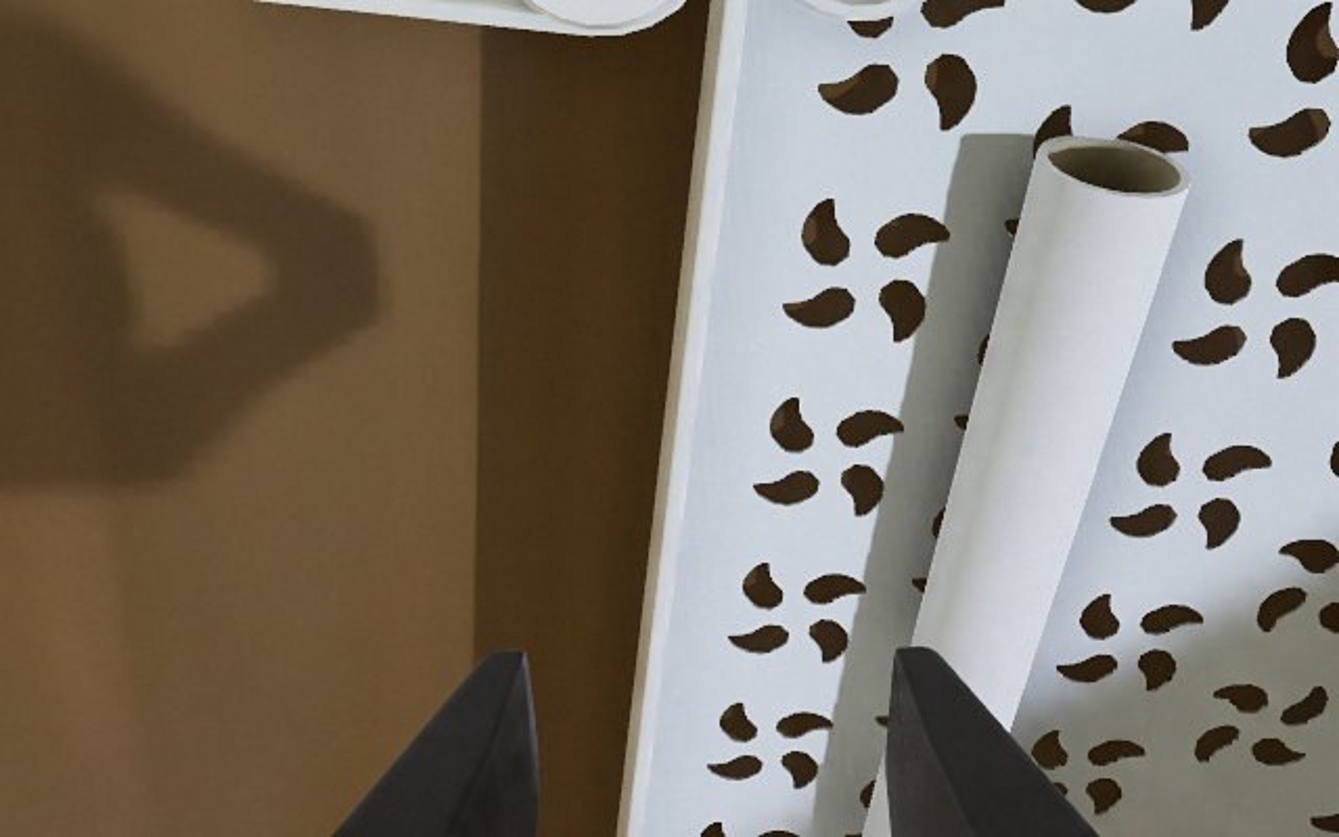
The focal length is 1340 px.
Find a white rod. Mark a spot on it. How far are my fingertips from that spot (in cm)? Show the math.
Where the fingertips would meet: at (710, 705), depth ≈ 11.0 cm
White rod: at (999, 584), depth ≈ 17.8 cm
Ahead = object depth − fingertip depth = 17.8 − 11.0 = 6.8 cm
Right of the fingertips ≈ 4.0 cm
Down from the fingertips ≈ -0.2 cm
Total distance = √(ahead² + right² + down²) = √(6.8² + 4.0² + (-0.2)²) = 7.9 cm
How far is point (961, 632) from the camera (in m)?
0.185
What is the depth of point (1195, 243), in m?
0.167
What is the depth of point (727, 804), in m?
0.229
